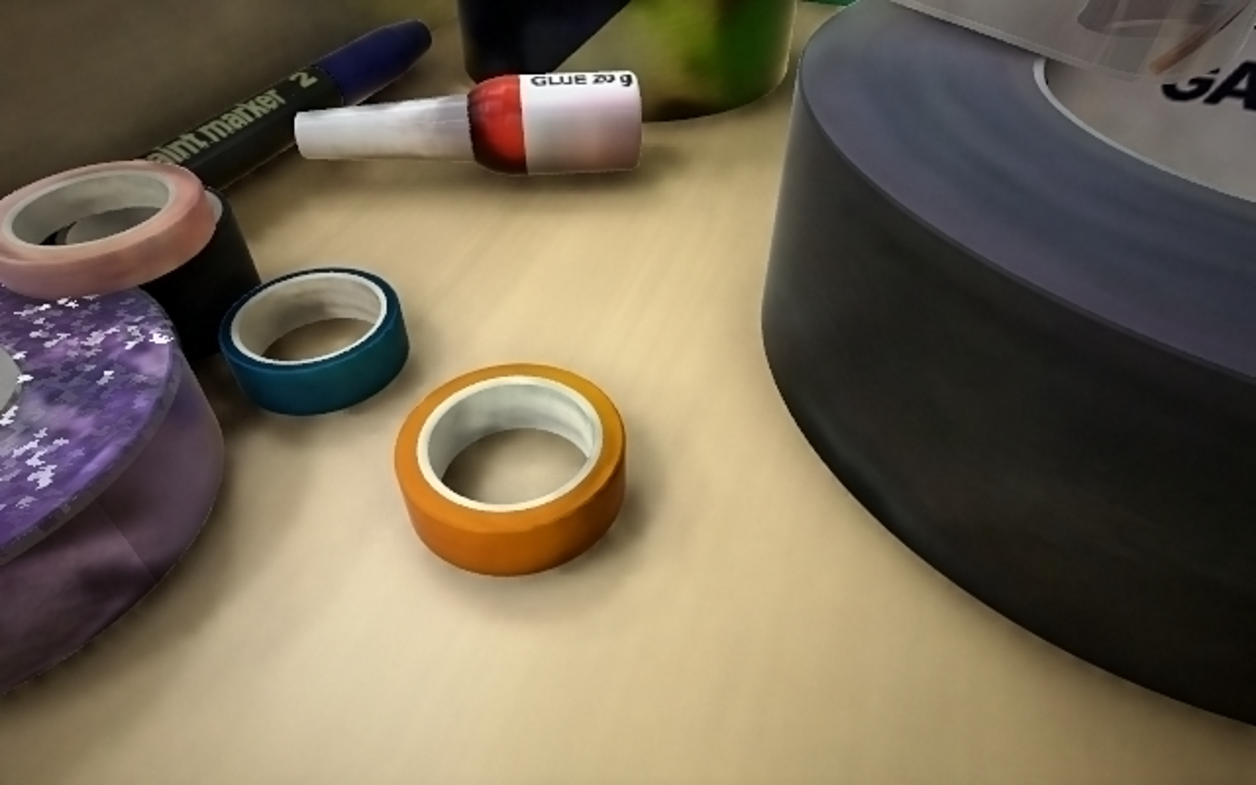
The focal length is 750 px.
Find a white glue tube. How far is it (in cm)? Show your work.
Position in the image: (595, 114)
Edge pixels: (469, 127), (641, 119)
Size in pixels = √((641 − 469)² + (127 − 119)²) = 172 px
Actual size ≈ 4.2 cm
Distance = focal length × actual size / size in pixels = 750 × 4.2 / 172 = 18.3 cm
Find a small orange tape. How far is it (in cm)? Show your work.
Position in the image: (511, 526)
Edge pixels: (394, 470), (626, 470)
Size in pixels = 626 − 394 = 232 px
Actual size ≈ 3.4 cm
Distance = focal length × actual size / size in pixels = 750 × 3.4 / 232 = 11.0 cm
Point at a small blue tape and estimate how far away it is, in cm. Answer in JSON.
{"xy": [301, 397], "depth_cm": 12.9}
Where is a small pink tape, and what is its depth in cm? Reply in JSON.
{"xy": [183, 191], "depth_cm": 13.1}
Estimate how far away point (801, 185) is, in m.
0.12
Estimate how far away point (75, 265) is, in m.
0.12
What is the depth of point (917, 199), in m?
0.09
